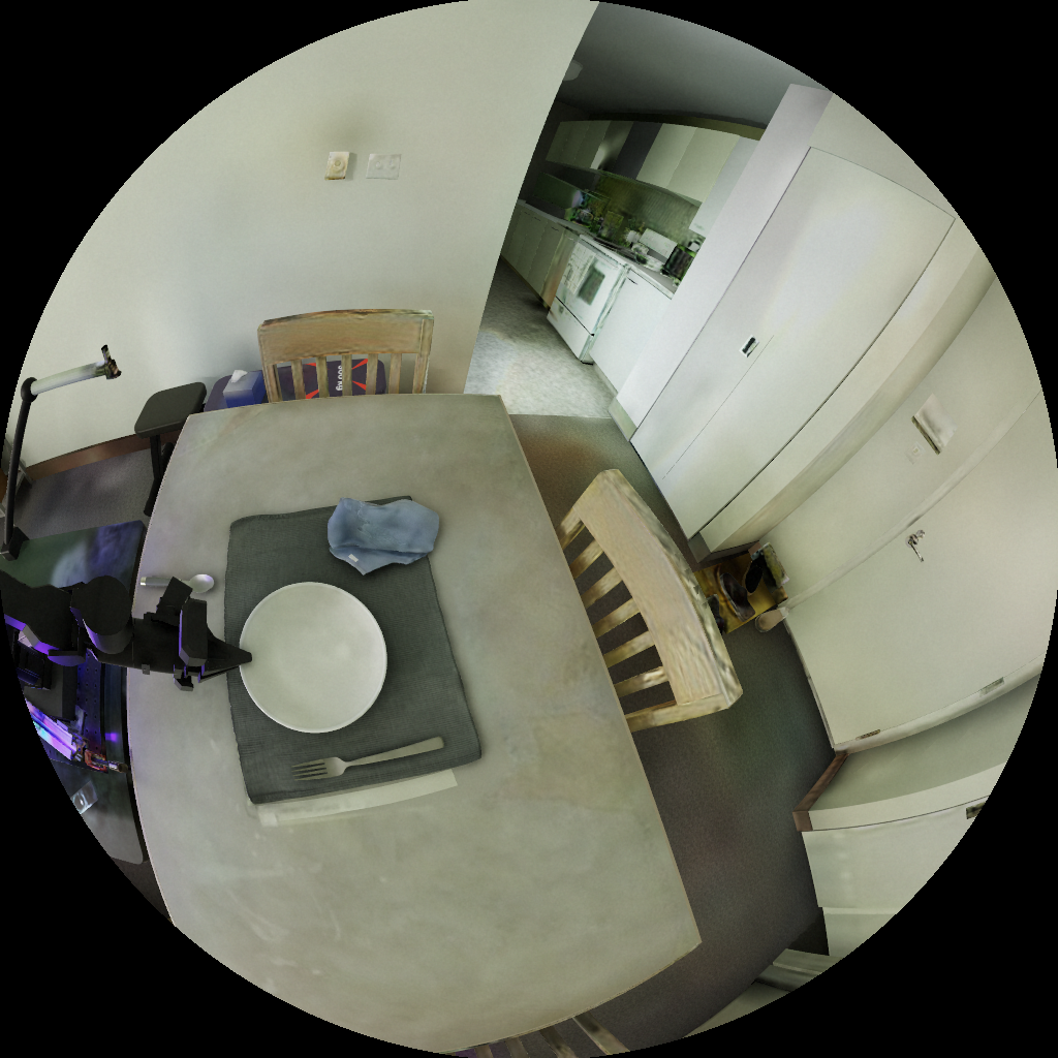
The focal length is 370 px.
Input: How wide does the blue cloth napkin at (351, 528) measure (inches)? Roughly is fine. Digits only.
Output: 4
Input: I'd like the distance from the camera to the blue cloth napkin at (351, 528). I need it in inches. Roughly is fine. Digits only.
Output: 20
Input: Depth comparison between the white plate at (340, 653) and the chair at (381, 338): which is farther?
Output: chair
